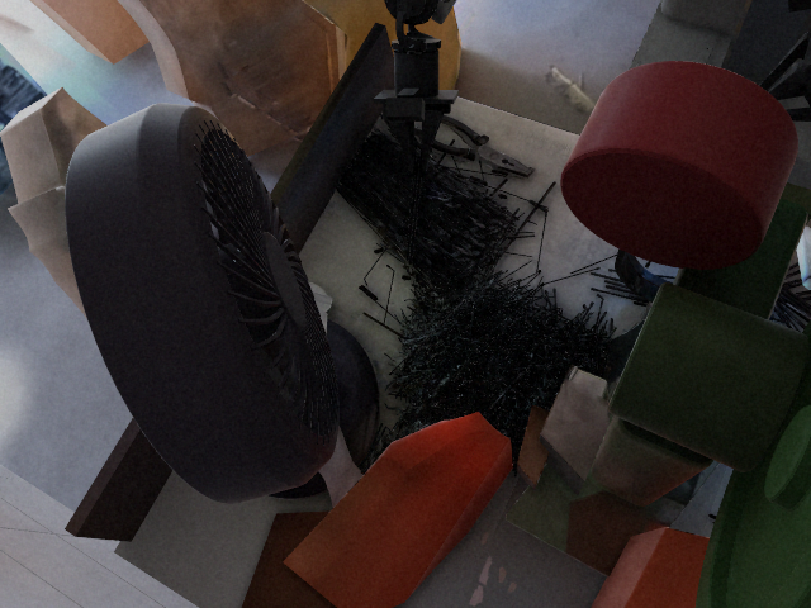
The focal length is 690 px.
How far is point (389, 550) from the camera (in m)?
0.73
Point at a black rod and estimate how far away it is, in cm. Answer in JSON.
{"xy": [416, 217], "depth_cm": 90.9}
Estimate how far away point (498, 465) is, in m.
0.73
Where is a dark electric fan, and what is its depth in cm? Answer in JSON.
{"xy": [231, 302], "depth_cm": 47.4}
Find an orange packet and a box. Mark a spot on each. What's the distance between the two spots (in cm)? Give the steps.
Orange packet: at (411, 522), depth: about 72.4 cm
Box: at (578, 413), depth: about 71.6 cm
Gap across the image: about 20.9 cm
Depth gap = 72.4 - 71.6 = 0.8 cm
Total distance = sqrt(gap across the image^2 + depth gap^2) = sqrt(20.9^2 + 0.8^2) = 20.9 cm
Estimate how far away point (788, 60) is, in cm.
74.2
